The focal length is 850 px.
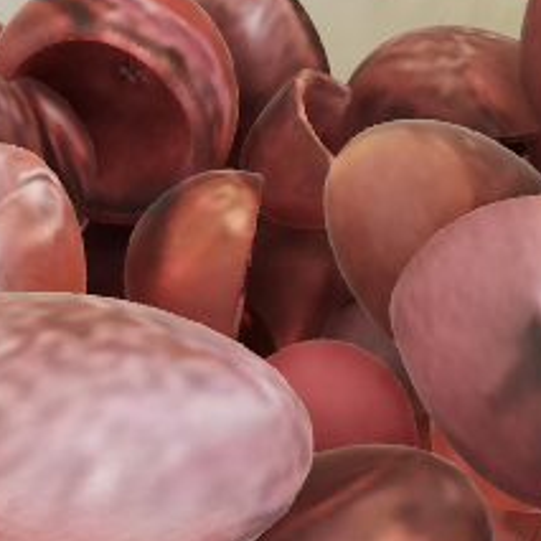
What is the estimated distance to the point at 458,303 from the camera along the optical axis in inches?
3.98

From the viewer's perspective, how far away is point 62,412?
0.07 metres

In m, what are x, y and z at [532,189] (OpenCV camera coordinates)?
(0.037, -0.011, 0.121)

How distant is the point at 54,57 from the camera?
0.478ft

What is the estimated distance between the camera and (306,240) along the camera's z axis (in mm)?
172

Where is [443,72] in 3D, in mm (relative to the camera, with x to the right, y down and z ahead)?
(29, -32, 149)

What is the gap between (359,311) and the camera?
16.2 cm

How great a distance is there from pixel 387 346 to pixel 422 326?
2.07 inches

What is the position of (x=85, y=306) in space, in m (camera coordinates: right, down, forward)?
(-0.018, 0.004, 0.084)

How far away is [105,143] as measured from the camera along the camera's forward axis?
15.5 centimetres

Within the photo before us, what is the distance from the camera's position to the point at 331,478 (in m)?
0.10

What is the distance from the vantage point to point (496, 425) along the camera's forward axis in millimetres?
96

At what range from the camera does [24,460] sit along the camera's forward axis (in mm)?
73
